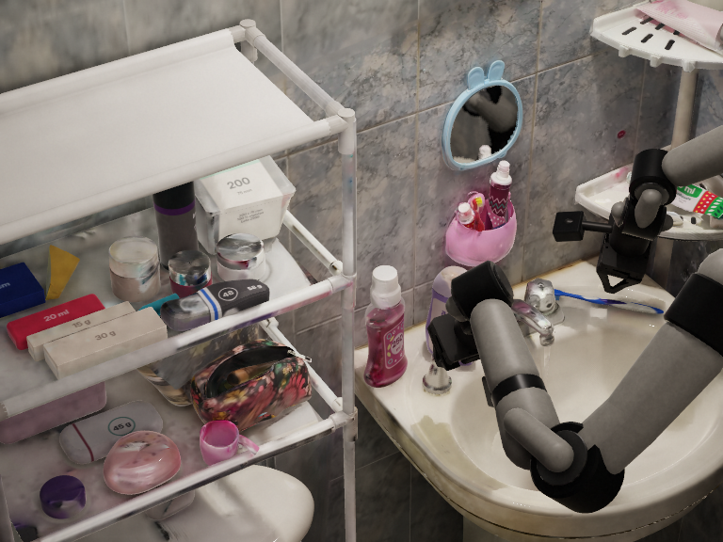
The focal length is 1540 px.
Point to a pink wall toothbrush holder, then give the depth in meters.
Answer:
(473, 250), 2.238 meters

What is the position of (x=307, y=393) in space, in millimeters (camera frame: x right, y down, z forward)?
(-70, 159, 1993)

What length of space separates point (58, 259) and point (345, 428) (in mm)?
428

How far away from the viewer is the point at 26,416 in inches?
75.24

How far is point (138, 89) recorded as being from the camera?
1.762 m

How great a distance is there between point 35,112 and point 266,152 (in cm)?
28.0

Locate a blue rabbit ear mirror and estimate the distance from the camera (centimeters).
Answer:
[479,127], 215.7 centimeters

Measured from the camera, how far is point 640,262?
7.255 ft

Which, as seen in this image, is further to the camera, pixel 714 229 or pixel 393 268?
pixel 714 229

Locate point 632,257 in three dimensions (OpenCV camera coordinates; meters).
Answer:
(0.388, -0.020, 2.214)

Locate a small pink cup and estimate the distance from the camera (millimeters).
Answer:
(225, 435), 1917 millimeters

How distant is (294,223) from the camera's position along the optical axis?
1.905 m

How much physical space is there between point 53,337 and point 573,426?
58.6 centimetres

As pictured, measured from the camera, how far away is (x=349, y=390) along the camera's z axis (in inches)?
75.70

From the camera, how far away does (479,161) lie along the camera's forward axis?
2.191 metres

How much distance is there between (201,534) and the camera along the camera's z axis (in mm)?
2121

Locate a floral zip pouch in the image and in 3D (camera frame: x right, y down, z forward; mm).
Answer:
(231, 404), at (-161, 164, 1904)

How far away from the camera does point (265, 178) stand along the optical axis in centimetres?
186.9

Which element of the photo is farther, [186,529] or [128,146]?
[186,529]

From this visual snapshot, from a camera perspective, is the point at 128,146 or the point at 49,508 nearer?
the point at 128,146

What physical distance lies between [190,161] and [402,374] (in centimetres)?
67.6

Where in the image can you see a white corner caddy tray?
(618, 18)
